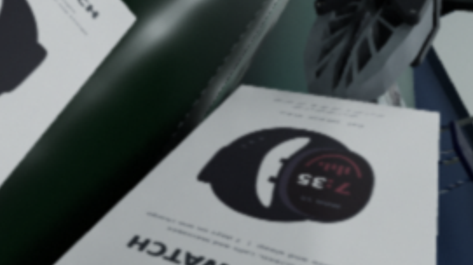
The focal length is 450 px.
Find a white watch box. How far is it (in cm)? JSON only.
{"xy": [180, 264], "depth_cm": 13.1}
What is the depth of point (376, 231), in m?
0.140
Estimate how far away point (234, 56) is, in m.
0.345
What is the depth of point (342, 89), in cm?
23.3
